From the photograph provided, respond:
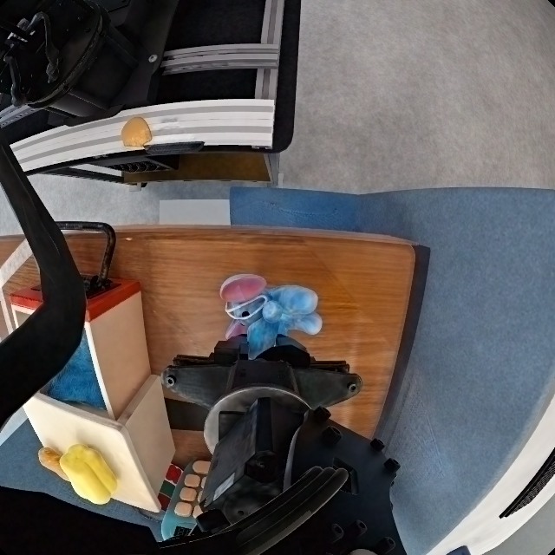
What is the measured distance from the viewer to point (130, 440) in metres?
0.173

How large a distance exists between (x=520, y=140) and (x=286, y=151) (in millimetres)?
1125

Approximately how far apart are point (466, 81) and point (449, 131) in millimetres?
306

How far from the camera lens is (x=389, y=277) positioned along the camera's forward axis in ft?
0.771

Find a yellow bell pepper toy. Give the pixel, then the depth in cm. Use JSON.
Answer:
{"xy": [104, 484], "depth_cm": 15.5}

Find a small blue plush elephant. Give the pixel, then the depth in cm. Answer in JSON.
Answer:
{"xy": [246, 298], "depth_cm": 16.8}

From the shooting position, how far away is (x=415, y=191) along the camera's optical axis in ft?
0.834

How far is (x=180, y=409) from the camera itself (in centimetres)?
27.3

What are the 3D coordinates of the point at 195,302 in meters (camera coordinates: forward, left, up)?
(0.242, 0.077, -0.023)

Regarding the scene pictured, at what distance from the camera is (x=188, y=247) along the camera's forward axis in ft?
0.755

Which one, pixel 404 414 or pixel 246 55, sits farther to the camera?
pixel 404 414

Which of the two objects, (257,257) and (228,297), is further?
(257,257)

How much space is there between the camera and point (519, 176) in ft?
2.611

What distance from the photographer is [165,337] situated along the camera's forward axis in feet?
0.824

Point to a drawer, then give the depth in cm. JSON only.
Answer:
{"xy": [127, 367], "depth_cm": 21.0}

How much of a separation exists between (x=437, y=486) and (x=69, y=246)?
19.34 inches

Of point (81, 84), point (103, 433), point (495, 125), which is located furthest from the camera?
point (495, 125)

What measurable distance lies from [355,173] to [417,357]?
2.388 feet

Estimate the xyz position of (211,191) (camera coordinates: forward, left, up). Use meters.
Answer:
(0.847, 0.223, 0.290)

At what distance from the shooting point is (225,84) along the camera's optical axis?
217 millimetres
